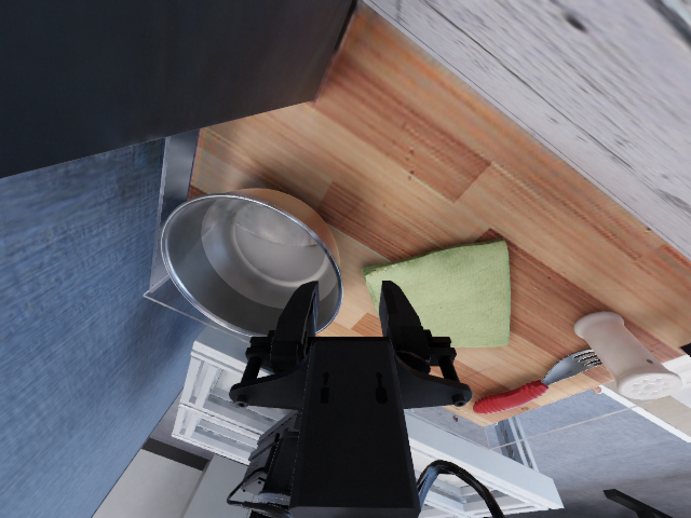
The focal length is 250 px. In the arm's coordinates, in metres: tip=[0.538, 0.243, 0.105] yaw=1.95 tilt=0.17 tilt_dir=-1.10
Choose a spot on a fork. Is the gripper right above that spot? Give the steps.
Fork: pixel (513, 399)
Spot straight below the gripper: (357, 256)
Gap right in the picture ~ 0.161 m
Gap up in the picture ~ -0.145 m
Picture right, in the arm's axes = (cos(yaw), sin(yaw)) = (cos(1.95), sin(1.95)) = (-0.370, 0.929)
Picture up, in the arm's axes = (-sin(yaw), cos(yaw)) = (-0.929, -0.370)
Move = gap right * picture right + gap up * picture up = 0.161 * (-0.370, 0.929) + (-0.145) * (-0.929, -0.370) = (0.075, 0.203) m
New position = tip + move = (0.538, 0.243) + (0.075, 0.203) = (0.613, 0.446) m
Length of the move = sqrt(0.075**2 + 0.203**2) = 0.216 m
Lined up (within 0.02 m)? 0.216 >= 0.02, so no
